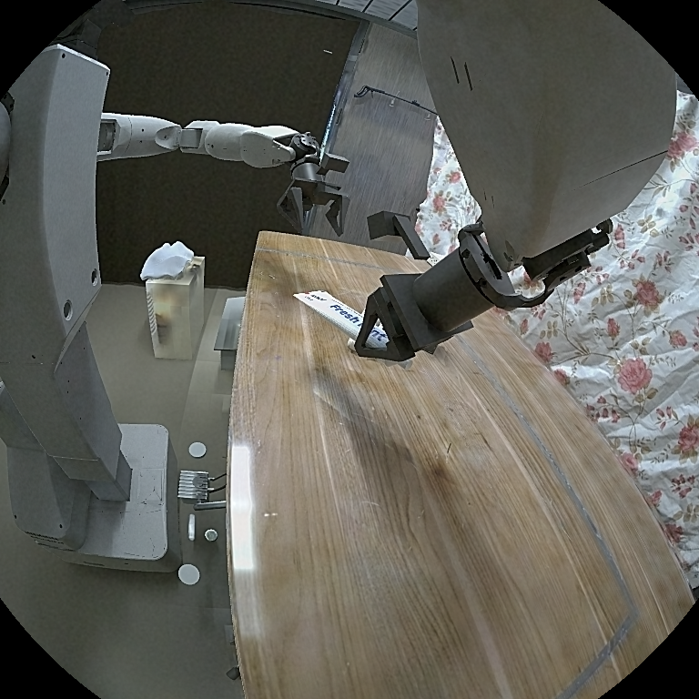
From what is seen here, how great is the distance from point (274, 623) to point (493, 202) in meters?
0.33

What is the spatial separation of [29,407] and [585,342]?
48.29 inches

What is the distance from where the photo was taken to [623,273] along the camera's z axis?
44.0 centimetres

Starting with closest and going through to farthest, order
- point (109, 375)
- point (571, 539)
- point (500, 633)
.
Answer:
1. point (500, 633)
2. point (571, 539)
3. point (109, 375)

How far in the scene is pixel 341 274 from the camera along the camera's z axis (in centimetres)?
76.9

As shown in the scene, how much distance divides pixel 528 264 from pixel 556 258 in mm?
25

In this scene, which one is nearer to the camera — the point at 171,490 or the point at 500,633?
the point at 500,633

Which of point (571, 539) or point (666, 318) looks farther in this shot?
point (666, 318)

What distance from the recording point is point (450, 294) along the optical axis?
216 millimetres

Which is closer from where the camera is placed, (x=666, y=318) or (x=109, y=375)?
(x=666, y=318)

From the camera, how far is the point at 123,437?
799mm

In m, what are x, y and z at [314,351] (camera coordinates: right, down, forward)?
(-0.055, 0.004, 0.465)

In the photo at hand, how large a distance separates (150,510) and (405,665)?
849 millimetres

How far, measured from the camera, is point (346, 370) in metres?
0.45

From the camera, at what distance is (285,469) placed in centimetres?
28.7

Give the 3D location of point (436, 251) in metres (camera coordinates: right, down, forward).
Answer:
(0.367, -0.413, 1.166)

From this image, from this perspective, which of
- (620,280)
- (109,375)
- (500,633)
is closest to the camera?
(500,633)

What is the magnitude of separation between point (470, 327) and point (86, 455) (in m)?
0.77

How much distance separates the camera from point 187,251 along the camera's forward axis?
143.8cm

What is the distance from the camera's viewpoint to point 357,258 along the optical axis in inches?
36.21

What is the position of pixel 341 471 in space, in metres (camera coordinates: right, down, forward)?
(-0.008, 0.133, 0.302)

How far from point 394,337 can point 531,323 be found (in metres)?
0.67

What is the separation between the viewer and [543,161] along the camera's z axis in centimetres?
6.6
